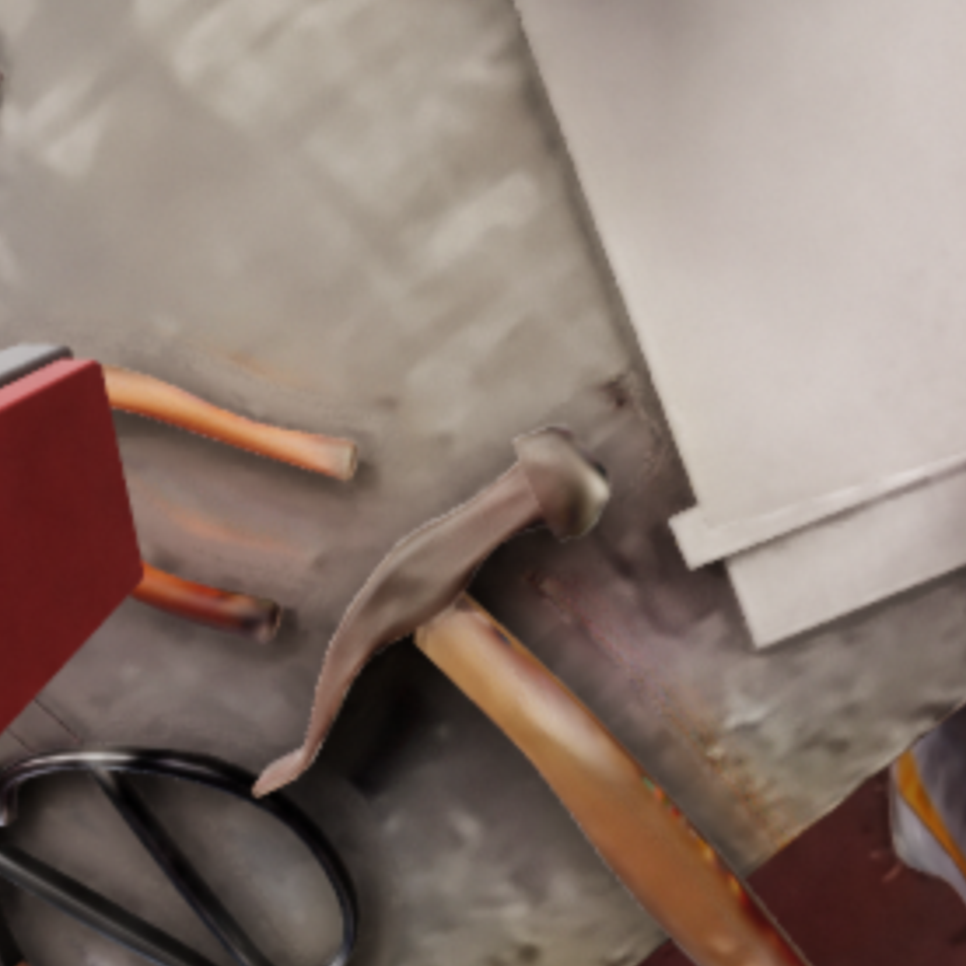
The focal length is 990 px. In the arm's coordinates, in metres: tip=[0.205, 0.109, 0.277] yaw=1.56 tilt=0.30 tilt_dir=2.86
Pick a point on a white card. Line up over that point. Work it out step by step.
White card: pixel (838, 575)
Spot straight below the gripper: (518, 435)
Error right in the image ≈ 0.097 m
Error up in the image ≈ -0.042 m
Image right, in the arm's axes = (cos(yaw), sin(yaw)) = (cos(1.56), sin(1.56)) = (0.011, 1.000)
Image up, in the arm's axes = (-sin(yaw), cos(yaw)) = (-1.000, 0.011)
Move = error right · image right + error up · image up = 0.097 · (0.011, 1.000) + (-0.042) · (-1.000, 0.011) = (0.043, 0.097) m
Goal = tip + move = (0.205, 0.109) + (0.043, 0.097) = (0.248, 0.206) m
Distance to move = √(0.043² + 0.097²) = 0.106 m
Lined up before moving (within 0.02 m)? 0.106 ≥ 0.02, so no
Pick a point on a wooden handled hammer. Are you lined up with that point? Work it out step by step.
Wooden handled hammer: pixel (428, 558)
Spot straight below the gripper: (518, 435)
Error right in the image ≈ -0.025 m
Error up in the image ≈ -0.032 m
Image right, in the arm's axes = (cos(yaw), sin(yaw)) = (cos(1.56), sin(1.56)) = (0.011, 1.000)
Image up, in the arm's axes = (-sin(yaw), cos(yaw)) = (-1.000, 0.011)
Move = error right · image right + error up · image up = -0.025 · (0.011, 1.000) + (-0.032) · (-1.000, 0.011) = (0.032, -0.025) m
Goal = tip + move = (0.205, 0.109) + (0.032, -0.025) = (0.237, 0.084) m
Distance to move = √(0.032² + (-0.025)²) = 0.041 m
Lined up (within 0.02 m)? 0.041 ≥ 0.02, so no
